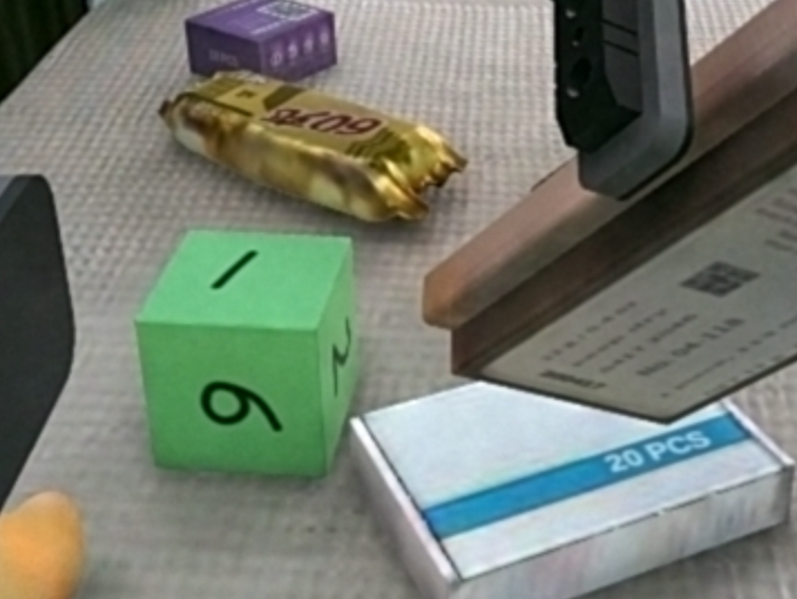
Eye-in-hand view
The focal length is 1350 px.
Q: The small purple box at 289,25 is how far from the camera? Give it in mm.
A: ~829 millimetres
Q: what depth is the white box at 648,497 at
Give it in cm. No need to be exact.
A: ~45 centimetres
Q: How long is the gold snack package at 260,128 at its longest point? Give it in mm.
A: ~156 millimetres
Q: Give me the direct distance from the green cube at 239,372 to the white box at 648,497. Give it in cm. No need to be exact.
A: ~15 centimetres
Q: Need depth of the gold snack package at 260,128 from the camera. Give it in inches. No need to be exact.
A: ~28 inches
